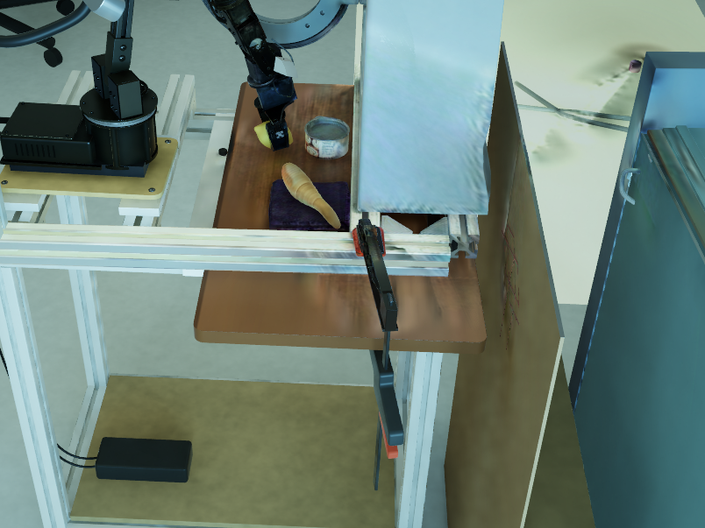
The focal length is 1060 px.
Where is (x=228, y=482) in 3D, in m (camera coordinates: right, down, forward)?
(-0.215, 0.381, 1.835)

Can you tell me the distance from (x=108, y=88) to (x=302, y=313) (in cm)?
39.2

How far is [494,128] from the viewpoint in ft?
5.044

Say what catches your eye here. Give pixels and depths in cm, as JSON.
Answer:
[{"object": "beige tapered cylinder", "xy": [300, 186], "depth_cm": 142.0}]

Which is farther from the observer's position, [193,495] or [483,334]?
[193,495]

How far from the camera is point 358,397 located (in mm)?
2010

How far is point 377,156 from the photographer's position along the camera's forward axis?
131.8 centimetres

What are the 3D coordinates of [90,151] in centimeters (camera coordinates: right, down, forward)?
(-33.8, -14.5, 136.4)

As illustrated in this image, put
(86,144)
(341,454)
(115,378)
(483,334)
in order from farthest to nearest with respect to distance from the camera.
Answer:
1. (115,378)
2. (341,454)
3. (86,144)
4. (483,334)

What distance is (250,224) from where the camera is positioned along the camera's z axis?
1413 millimetres

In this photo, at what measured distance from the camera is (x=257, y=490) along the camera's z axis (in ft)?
5.984

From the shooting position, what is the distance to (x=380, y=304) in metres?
1.204

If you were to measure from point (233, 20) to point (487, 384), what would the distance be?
607mm

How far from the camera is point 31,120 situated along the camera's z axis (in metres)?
1.385

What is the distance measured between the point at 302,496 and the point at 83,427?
44.5 centimetres

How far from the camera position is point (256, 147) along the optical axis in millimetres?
1565

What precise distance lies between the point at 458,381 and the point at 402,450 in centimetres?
17.2

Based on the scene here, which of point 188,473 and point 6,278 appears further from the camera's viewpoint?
point 188,473
